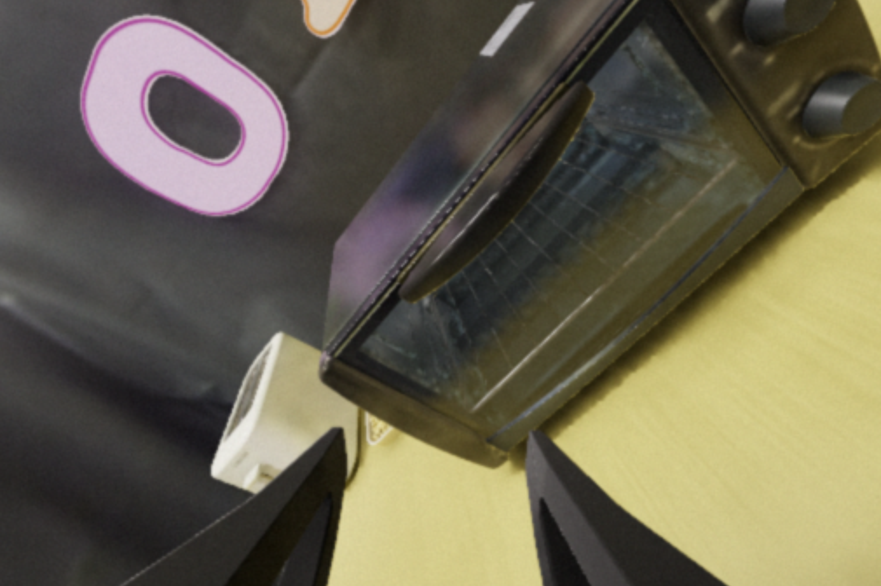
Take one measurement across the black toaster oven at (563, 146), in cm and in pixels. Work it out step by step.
Actual size ~ 26.1 cm
Edges: (480, 52), (692, 291)
Apparent size = sqrt((692 - 480)**2 + (291 - 52)**2) = 319 px
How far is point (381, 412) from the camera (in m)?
0.303
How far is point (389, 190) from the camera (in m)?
0.395
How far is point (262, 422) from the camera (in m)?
0.522
